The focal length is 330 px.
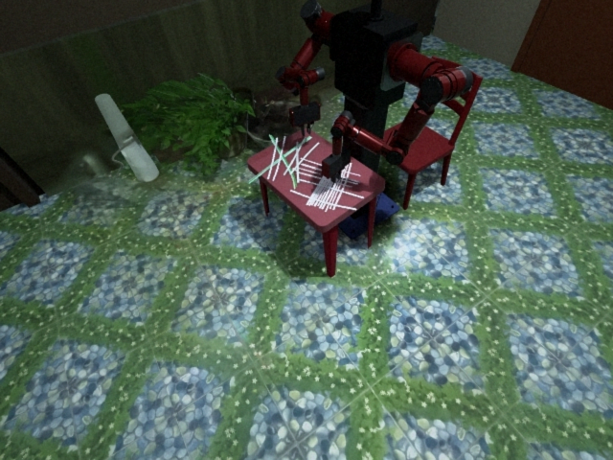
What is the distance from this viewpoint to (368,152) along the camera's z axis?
1.734 meters

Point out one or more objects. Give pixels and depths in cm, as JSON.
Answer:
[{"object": "white pipe", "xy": [121, 128], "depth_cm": 209.3}, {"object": "potted green plant", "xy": [213, 139], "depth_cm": 221.8}]

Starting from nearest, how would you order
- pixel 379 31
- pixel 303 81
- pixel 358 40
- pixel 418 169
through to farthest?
1. pixel 379 31
2. pixel 358 40
3. pixel 303 81
4. pixel 418 169

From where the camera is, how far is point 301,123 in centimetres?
162.7

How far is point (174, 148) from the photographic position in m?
2.313

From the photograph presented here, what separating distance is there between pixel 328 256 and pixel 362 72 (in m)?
0.884

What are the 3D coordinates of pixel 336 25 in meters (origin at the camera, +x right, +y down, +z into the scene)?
(0.128, -0.867, 1.380)

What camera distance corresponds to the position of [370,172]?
5.431ft

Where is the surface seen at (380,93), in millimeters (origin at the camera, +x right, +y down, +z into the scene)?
(320, -588, 1401)

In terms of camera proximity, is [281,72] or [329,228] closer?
[329,228]

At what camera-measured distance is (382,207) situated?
214.5cm

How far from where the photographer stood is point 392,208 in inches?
84.09

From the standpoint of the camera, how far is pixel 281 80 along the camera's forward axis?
168.9 centimetres

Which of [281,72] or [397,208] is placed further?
[397,208]

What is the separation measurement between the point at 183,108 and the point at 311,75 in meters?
1.161

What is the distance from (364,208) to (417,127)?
0.895 m

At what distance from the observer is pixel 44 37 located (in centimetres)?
189.0

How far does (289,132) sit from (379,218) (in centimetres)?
98.6
